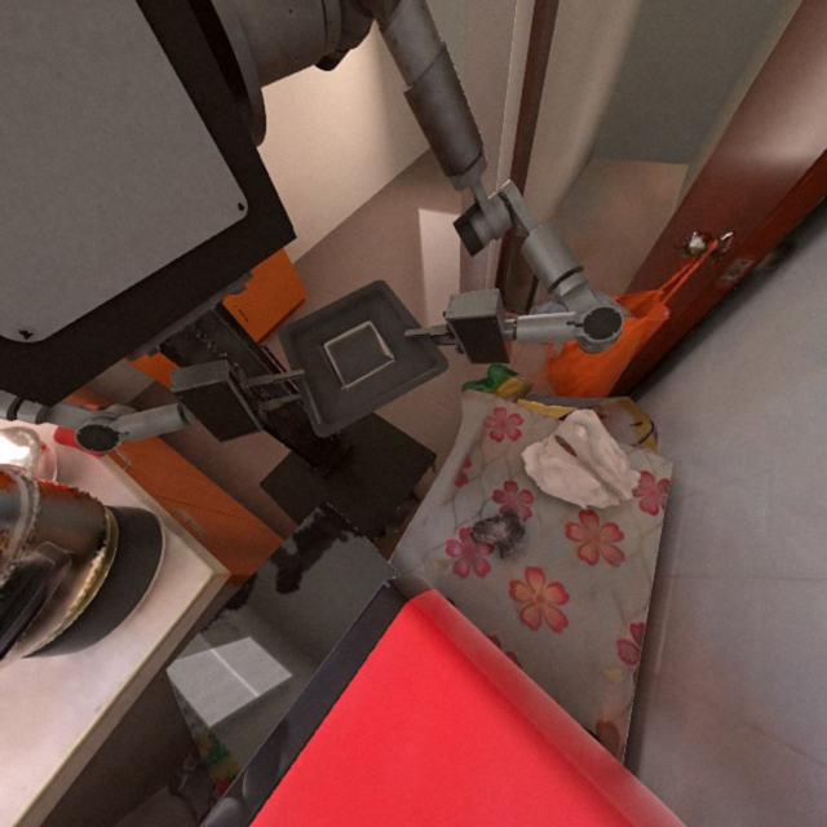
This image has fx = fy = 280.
Q1. Width across the white cloth, please. (in m) A rough figure will do. Number only.
A1. 0.16

Q2. Using depth, how far is the steamer pot at <75, 548> from the white cloth at <554, 467>, in m? A rough figure will do. Number only.
A2. 0.79

Q3. What distance separates the white cloth from the camera, in m? A rough figure will do. Number only.
A3. 0.52

